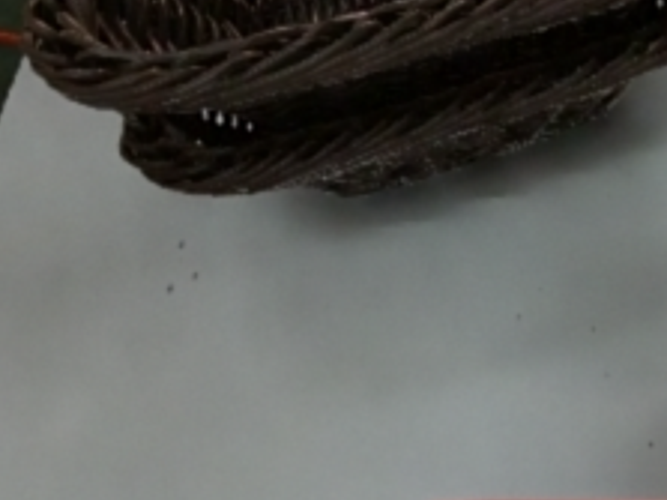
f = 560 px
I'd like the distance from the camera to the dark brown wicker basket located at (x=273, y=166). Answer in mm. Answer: 176 millimetres
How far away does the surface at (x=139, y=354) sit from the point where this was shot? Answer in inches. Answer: 10 inches
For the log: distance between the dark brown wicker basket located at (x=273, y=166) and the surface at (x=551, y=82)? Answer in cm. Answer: 8 centimetres
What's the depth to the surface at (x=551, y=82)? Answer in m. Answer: 0.16 metres
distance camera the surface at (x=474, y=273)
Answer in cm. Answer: 21 centimetres
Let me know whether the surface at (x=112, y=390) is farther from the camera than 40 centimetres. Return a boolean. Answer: False
